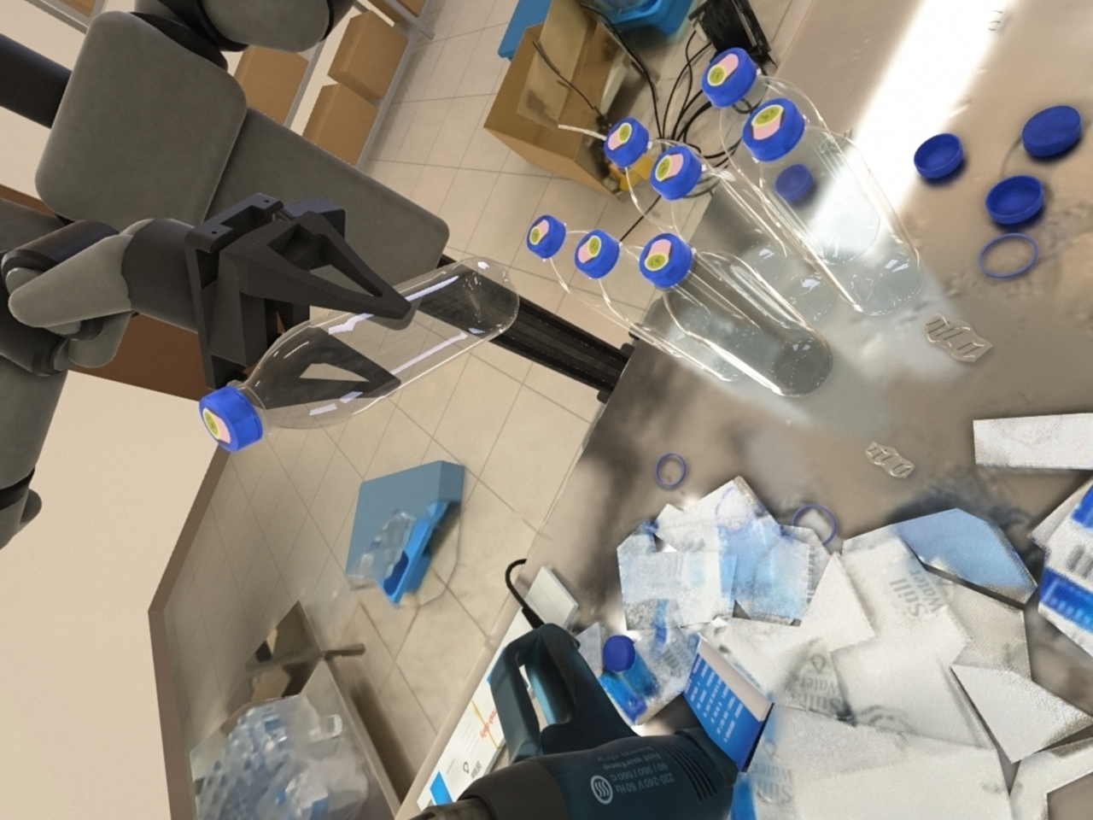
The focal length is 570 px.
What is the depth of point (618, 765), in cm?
35.1
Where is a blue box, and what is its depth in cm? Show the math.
Location: (414, 528)
Opposite edges: (394, 602), (416, 466)
Apparent size = √((416 − 394)² + (602 − 466)²) = 138 px
Real size ≈ 50.5 cm
Distance = focal length × real size ÷ apparent size = 570 × 50.5 ÷ 138 = 208.6 cm
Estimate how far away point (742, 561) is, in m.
0.45
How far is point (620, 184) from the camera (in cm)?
193.4
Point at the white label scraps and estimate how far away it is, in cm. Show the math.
Location: (913, 755)
Opposite edges: (760, 739), (1028, 653)
Apparent size = √((1028 − 760)² + (739 − 653)²) = 281 px
Real size ≈ 16.9 cm
Distance = focal length × real size ÷ apparent size = 570 × 16.9 ÷ 281 = 34.3 cm
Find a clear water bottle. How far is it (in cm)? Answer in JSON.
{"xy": [301, 389], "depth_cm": 27.1}
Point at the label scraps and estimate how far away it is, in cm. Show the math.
Location: (702, 588)
Opposite edges: (618, 556), (825, 548)
Apparent size = √((825 − 618)² + (556 − 548)²) = 207 px
Real size ≈ 17.8 cm
Distance = focal length × real size ÷ apparent size = 570 × 17.8 ÷ 207 = 49.0 cm
